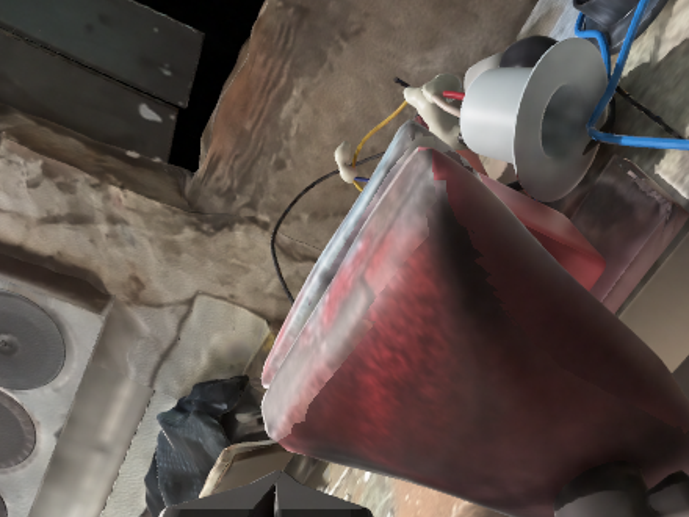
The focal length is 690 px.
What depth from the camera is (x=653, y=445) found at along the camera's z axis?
7.14 inches

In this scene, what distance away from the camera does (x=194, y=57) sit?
0.596 metres

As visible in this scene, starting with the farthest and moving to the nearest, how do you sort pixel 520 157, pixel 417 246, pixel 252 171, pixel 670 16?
pixel 252 171, pixel 670 16, pixel 520 157, pixel 417 246

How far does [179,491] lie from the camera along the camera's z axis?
1.910ft

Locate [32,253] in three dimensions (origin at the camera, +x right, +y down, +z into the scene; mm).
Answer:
(-279, -5, 600)

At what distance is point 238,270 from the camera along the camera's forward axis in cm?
62.1

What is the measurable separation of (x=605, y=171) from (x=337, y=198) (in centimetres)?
31.6

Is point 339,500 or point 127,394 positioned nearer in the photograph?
point 339,500

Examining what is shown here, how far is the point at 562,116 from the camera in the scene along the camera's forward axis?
31.0 centimetres

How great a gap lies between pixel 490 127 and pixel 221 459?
30.2 cm

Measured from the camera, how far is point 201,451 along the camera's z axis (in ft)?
1.826

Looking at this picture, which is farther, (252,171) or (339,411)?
(252,171)

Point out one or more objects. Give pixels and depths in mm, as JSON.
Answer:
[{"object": "white socket", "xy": [506, 94], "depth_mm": 291}]

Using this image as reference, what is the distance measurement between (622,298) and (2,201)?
0.515 meters

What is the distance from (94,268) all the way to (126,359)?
0.353 ft

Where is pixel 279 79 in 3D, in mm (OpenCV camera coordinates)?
(-52, -144, 550)

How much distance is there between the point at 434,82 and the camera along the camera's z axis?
0.342m

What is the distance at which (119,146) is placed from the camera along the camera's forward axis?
0.623 meters
